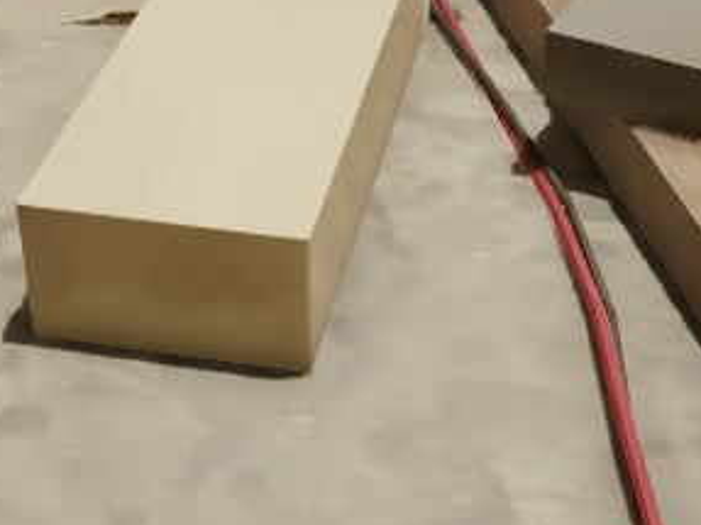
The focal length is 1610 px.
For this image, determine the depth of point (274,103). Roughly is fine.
Depth: 34 cm.
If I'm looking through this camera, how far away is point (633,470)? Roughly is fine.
The depth is 30 cm.
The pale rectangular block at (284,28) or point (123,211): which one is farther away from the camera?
The pale rectangular block at (284,28), it's more distant.
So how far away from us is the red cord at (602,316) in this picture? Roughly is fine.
Approximately 33 cm.
